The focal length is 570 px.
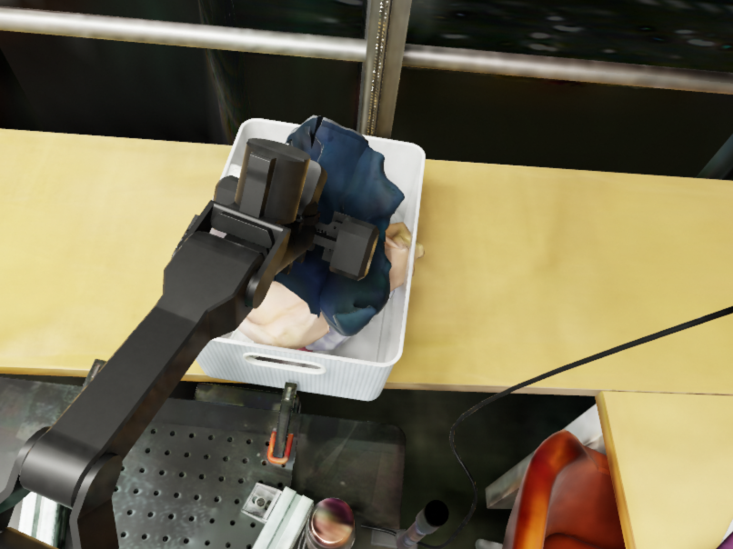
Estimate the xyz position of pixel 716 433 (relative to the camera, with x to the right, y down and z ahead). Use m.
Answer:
(0.531, 0.241, 0.848)

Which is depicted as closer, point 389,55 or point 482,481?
point 389,55

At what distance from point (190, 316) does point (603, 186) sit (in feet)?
3.01

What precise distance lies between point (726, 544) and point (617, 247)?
49.3 cm

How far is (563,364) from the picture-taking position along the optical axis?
890 millimetres

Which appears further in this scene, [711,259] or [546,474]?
[711,259]

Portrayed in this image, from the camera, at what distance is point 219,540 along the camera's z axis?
27.58 inches

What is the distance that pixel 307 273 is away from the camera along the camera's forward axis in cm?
67.1

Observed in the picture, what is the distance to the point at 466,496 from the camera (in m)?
1.49

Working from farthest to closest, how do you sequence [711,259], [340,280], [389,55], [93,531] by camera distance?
[711,259] > [389,55] > [340,280] > [93,531]

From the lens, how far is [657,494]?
793 millimetres

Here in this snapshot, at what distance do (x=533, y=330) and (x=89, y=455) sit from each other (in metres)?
0.72

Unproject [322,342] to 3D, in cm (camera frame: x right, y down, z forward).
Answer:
(-6.3, 9.8, 82.3)

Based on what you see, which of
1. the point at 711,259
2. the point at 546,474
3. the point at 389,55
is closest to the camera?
the point at 546,474

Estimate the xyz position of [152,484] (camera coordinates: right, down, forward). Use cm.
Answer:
(-27.2, 26.7, 72.9)

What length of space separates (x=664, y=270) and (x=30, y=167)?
1.13 m

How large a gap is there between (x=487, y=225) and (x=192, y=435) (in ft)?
1.98

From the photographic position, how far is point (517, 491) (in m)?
1.28

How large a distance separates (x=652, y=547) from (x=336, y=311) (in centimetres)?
53.7

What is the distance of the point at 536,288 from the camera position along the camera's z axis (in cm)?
96.2

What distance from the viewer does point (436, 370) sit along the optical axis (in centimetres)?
86.8

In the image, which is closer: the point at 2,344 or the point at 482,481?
the point at 2,344

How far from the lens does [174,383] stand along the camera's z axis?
1.366 feet
